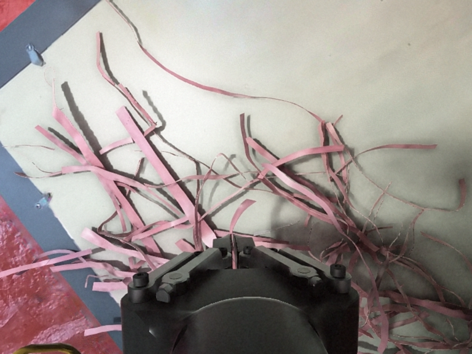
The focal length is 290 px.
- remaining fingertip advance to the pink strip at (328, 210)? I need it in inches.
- 0.3 in
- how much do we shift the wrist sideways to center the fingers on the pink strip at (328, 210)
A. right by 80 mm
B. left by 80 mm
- A.
